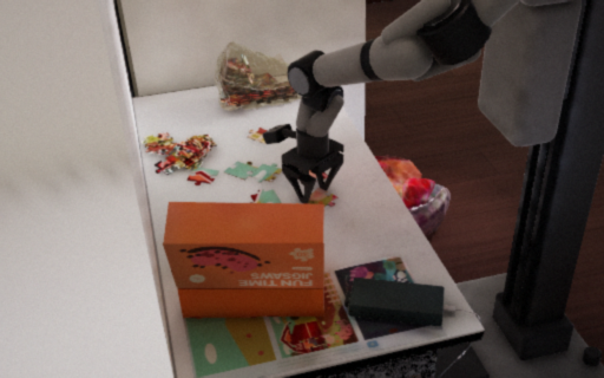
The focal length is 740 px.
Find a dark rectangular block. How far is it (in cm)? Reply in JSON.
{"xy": [369, 297], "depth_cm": 111.3}
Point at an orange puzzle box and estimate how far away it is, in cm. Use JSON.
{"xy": [277, 278], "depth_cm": 106.2}
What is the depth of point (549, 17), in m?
1.21
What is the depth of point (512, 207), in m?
2.55
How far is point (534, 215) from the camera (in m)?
1.59
